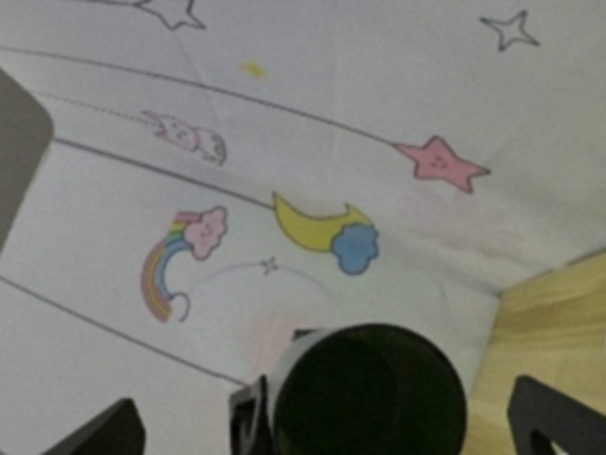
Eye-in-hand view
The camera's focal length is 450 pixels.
Q1. Say which is more distant from the camera: pixel (368, 211) or the black mug at (368, 431).
A1. Pixel (368, 211).

Q2. Find the real distance, not the image one, between the black mug at (368, 431) and pixel (152, 67). Roughly is fine.
A2. 45 centimetres.

Q3. Estimate the camera's range to pixel (152, 67). Roughly is fine.
A3. 49 centimetres.

